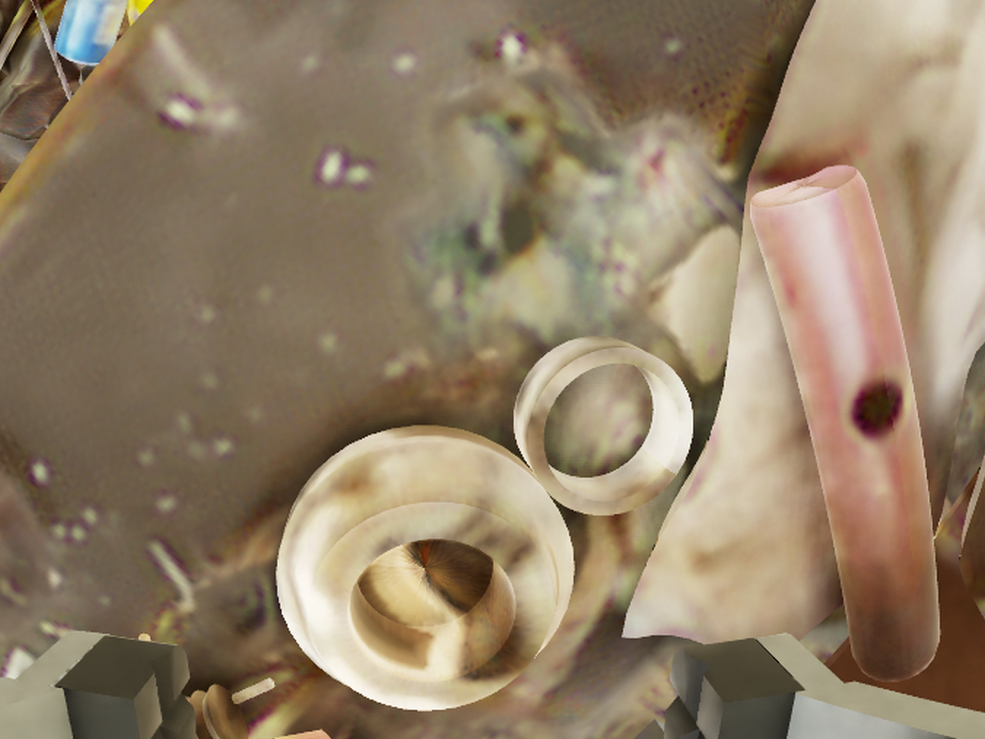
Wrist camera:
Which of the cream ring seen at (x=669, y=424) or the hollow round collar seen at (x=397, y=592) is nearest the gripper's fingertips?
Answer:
That would be the hollow round collar.
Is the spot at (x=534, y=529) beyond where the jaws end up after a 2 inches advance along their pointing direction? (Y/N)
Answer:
N
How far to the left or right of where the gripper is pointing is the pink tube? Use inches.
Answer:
Should be 2.5 inches to the right.
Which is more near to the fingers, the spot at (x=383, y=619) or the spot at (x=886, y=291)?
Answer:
It's the spot at (x=383, y=619).
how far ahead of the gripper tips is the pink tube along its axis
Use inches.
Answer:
0.4 inches along the approach axis.
